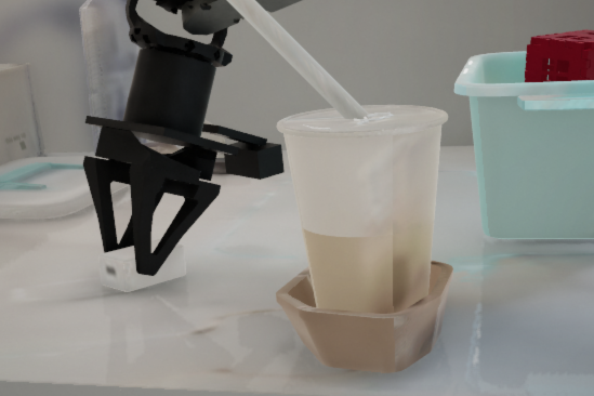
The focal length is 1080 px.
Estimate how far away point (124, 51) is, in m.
1.25
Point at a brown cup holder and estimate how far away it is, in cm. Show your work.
Position in the image: (373, 354)
Edges: (291, 323), (443, 315)
Apparent span = √((443 − 291)² + (323 − 315)²) = 152 px
Real span ≈ 8.6 cm
Depth = focal length × real span / apparent span = 1080 × 8.6 / 152 = 61.1 cm
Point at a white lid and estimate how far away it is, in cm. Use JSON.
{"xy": [20, 196], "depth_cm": 103.8}
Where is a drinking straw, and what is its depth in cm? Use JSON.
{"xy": [284, 39], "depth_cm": 61.4}
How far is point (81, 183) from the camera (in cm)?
108.0
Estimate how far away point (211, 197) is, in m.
0.77
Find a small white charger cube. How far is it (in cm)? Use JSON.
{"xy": [117, 277], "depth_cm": 75.8}
